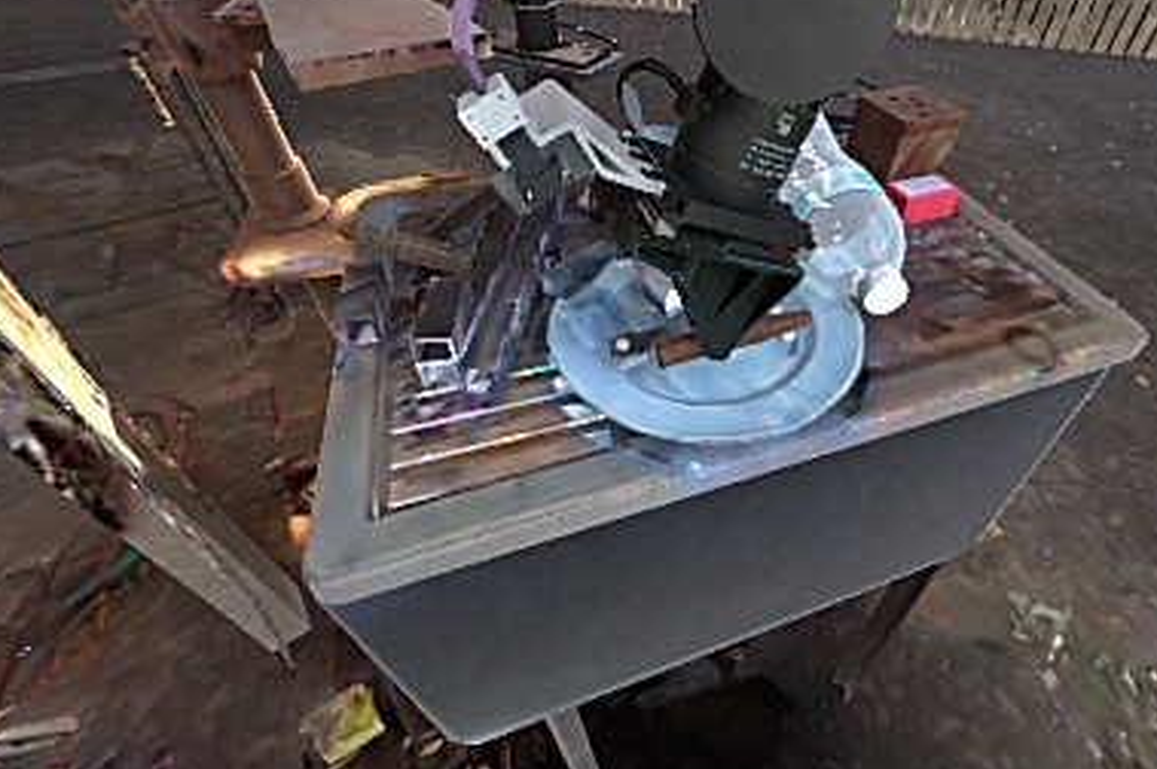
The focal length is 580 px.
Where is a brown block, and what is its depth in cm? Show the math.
Position in the image: (899, 117)
Edges: (852, 116), (949, 154)
Size in pixels = √((949 - 852)² + (154 - 116)²) = 104 px
Actual size ≈ 9.3 cm
Distance from the camera = focal length · actual size / size in pixels = 580 · 9.3 / 104 = 51.9 cm
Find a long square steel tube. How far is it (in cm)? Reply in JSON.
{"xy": [493, 254], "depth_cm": 44.3}
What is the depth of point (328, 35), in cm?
42.0
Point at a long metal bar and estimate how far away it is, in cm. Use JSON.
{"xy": [499, 331], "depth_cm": 37.9}
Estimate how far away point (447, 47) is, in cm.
40.9
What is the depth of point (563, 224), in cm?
52.3
